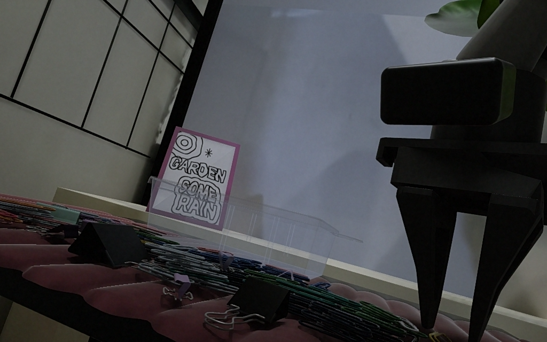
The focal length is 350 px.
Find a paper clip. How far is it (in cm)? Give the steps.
Location: (180, 266)
Edge pixels: (165, 262), (228, 278)
Size in pixels = sqrt((228 - 165)^2 + (278 - 262)^2) = 65 px
Actual size: about 2.9 cm
Depth = focal length * actual size / size in pixels = 350 * 2.9 / 65 = 15.6 cm
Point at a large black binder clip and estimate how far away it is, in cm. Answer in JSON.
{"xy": [106, 240], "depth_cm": 16.7}
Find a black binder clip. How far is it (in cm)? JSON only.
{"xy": [253, 292], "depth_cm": 14.8}
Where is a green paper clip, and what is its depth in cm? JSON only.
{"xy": [292, 290], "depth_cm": 16.4}
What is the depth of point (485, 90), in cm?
11.8
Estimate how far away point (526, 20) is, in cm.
18.4
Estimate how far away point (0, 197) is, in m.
0.312
